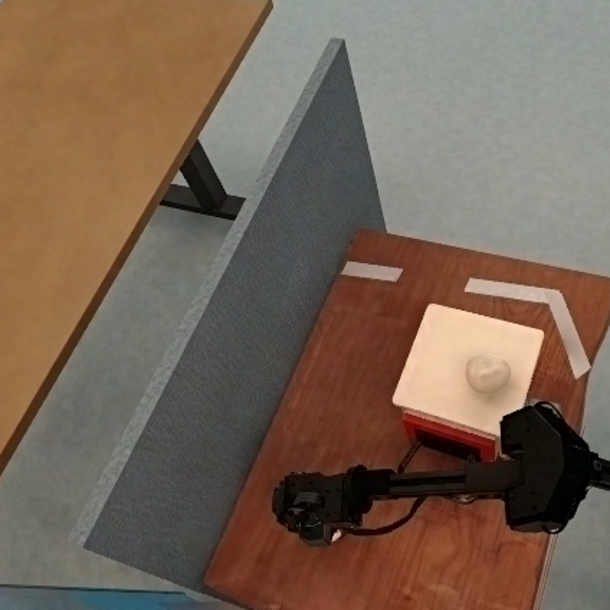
**From the camera, how far is the red drawer near column 465, row 442?**
33.4 in

**How far is the red drawer near column 465, row 442 from point column 291, row 517?**
9.6 in

**Find the depth of point column 29, row 131.**
57.1 in

**distance camera point column 291, row 517**
29.5 in

**i need the depth for point column 492, row 348**
34.2 in

**please estimate depth for point column 38, row 374**
44.5 in

**Estimate the true distance between point column 263, row 3 and point column 38, row 374.**
35.9 in

